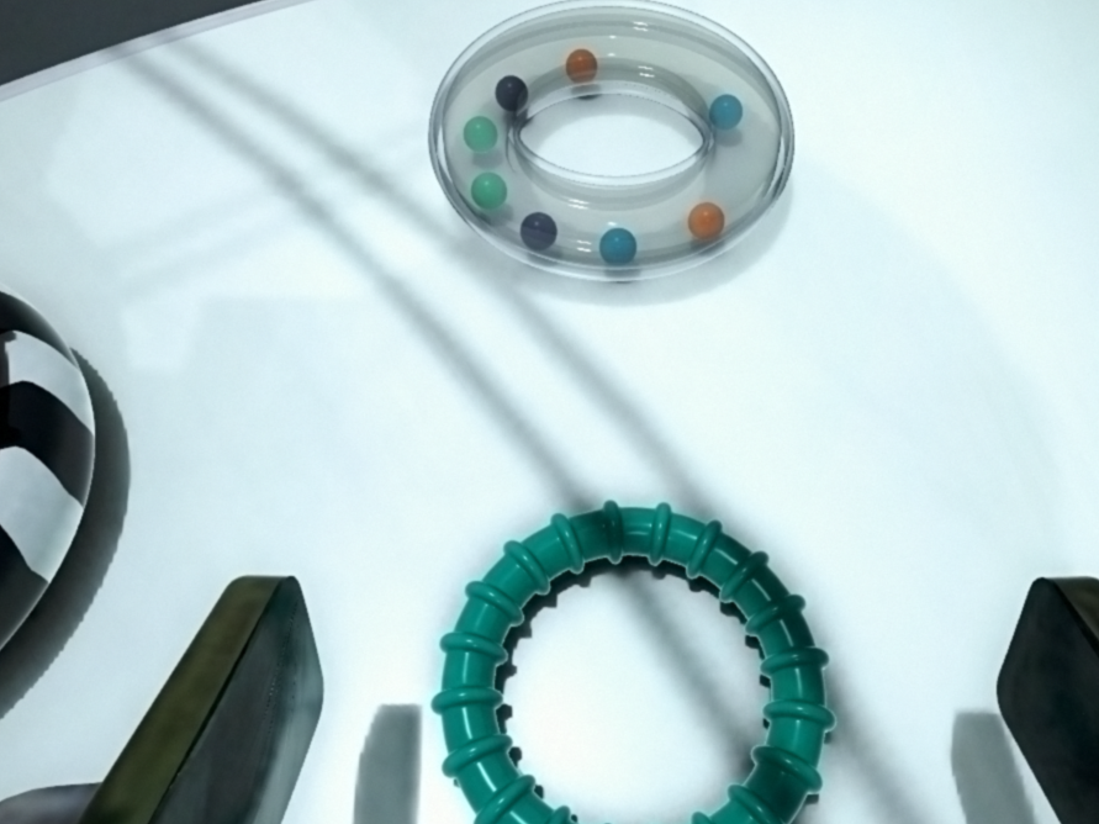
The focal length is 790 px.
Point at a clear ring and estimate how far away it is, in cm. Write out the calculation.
Location: (741, 84)
Edge pixels: (428, 139), (794, 139)
Size in the image = 794 − 428 = 366 px
Physical size ≈ 7.9 cm
Depth = focal length × physical size / size in the image = 790 × 7.9 / 366 = 17.1 cm
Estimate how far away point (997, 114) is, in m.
0.205
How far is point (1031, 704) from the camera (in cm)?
9.2
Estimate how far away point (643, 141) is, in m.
0.198
